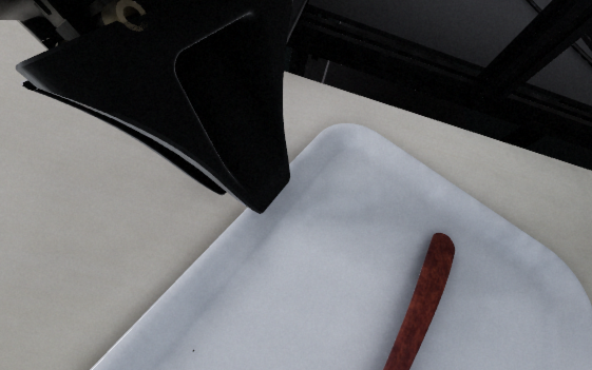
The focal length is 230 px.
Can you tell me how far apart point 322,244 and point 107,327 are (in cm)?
10.3

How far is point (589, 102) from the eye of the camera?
273mm

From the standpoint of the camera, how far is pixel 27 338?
0.334ft

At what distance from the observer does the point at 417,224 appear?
14.6cm

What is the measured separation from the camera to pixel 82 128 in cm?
14.6

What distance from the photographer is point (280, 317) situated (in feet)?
0.370

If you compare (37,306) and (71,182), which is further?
(71,182)

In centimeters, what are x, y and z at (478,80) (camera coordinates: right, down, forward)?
(22.0, -12.5, 25.4)

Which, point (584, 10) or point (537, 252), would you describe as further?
point (584, 10)

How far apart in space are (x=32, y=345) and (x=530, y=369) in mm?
233

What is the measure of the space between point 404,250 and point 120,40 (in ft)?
0.495

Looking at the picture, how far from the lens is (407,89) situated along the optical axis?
0.574m

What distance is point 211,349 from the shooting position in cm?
10.4

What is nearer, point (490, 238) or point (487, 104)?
point (490, 238)

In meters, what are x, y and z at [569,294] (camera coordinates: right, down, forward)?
(0.172, 0.069, 0.134)

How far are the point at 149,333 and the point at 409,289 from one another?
12.6 centimetres

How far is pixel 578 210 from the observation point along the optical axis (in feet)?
0.594

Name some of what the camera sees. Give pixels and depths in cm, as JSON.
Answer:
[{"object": "brown wooden spoon", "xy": [439, 255], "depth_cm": 13.0}]
